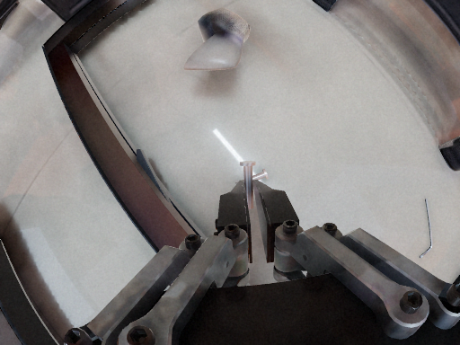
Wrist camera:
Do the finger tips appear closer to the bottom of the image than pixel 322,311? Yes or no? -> No
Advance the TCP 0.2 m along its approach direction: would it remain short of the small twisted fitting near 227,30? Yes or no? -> No
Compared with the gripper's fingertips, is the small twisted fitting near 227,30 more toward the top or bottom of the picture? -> Top
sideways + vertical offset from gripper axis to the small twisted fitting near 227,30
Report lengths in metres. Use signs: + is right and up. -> -0.014, 0.116
